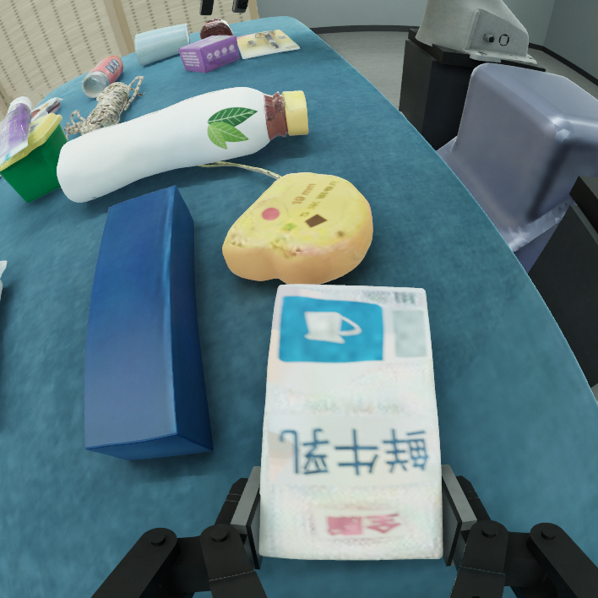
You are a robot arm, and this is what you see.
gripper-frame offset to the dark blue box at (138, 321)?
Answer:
10.0 centimeters left, 6.3 centimeters up and 2.8 centimeters forward
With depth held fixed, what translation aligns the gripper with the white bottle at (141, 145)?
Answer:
16.0 centimeters left and 18.7 centimeters up
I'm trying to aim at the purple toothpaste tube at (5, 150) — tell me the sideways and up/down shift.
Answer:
31.2 centimeters left and 21.3 centimeters up
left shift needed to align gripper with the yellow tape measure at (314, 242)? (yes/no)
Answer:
yes
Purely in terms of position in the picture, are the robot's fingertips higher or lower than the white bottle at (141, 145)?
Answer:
lower
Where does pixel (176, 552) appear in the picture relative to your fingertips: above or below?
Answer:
below
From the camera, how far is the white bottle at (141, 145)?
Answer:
around 21.1 centimeters
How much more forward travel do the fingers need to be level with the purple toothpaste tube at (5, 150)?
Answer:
around 9.0 centimeters
